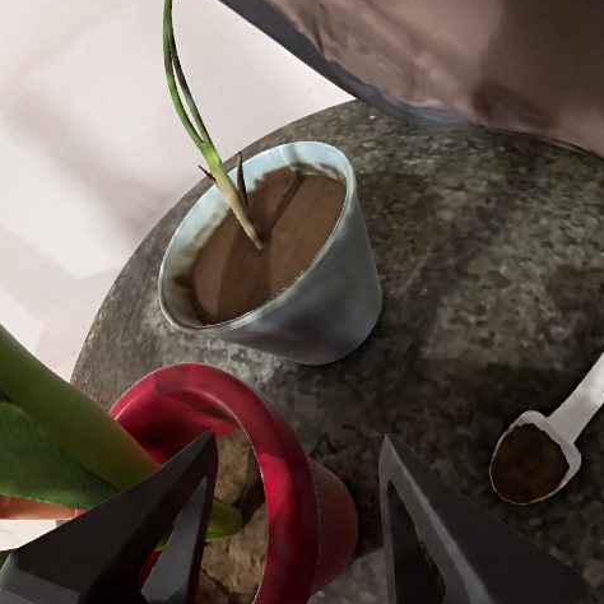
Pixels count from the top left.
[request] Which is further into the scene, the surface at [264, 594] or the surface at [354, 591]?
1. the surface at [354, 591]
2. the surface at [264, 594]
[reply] 1
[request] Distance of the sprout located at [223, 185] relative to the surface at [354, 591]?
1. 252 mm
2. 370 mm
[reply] 1
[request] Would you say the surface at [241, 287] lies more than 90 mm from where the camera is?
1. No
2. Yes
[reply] 2
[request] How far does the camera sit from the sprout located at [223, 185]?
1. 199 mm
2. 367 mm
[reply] 1
